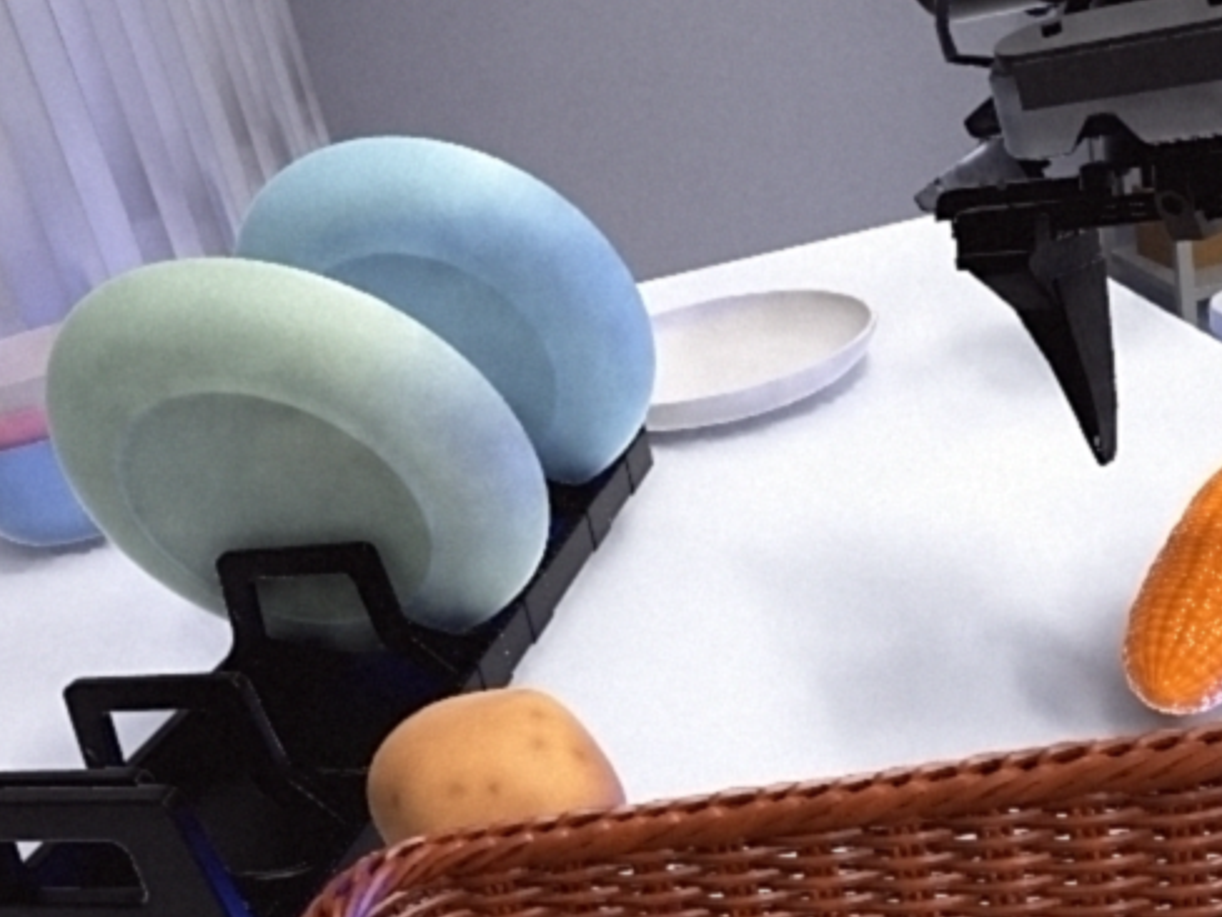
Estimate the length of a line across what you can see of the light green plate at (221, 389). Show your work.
Physical size ~ 18.0 cm
Edges: (47, 431), (535, 453)
Size in pixels = sqrt((535 - 47)**2 + (453 - 431)**2) = 488 px
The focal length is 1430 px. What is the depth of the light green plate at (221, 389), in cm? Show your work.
Depth = focal length * physical size / size in pixels = 1430 * 18.0 / 488 = 52.7 cm
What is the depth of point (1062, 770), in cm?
33.7
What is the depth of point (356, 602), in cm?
55.9
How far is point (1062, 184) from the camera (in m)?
0.472
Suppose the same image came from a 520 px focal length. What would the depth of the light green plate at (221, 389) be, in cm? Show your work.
Depth = focal length * physical size / size in pixels = 520 * 18.0 / 488 = 19.2 cm
